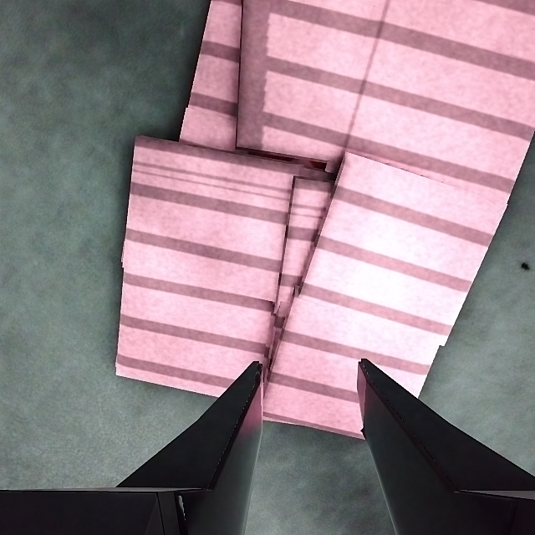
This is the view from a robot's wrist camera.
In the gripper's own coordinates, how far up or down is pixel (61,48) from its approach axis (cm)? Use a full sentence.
In the eye-in-hand camera, the up/down gap between the gripper's aim and pixel (61,48) is 11.5 centimetres up.
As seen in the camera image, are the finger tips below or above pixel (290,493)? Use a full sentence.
The finger tips appear above pixel (290,493) in the camera image.
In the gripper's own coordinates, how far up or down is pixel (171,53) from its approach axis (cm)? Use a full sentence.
In the eye-in-hand camera, the up/down gap between the gripper's aim and pixel (171,53) is 11.1 centimetres up.
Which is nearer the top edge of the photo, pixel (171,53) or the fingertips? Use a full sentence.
Pixel (171,53) is nearer the top of the photo than the fingertips.
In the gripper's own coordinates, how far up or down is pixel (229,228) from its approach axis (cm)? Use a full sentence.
In the eye-in-hand camera, the up/down gap between the gripper's aim and pixel (229,228) is 2.2 centimetres up.
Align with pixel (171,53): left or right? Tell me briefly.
Measured against the claw, pixel (171,53) lies left.
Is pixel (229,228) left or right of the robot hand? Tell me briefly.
In this image, pixel (229,228) sits on the gripper's left.
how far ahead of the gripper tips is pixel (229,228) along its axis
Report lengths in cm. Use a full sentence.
Measured along the approach axis, the fingertips are short of pixel (229,228) by 10.0 centimetres.
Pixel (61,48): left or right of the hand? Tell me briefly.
Pixel (61,48) is positioned to the gripper's left.
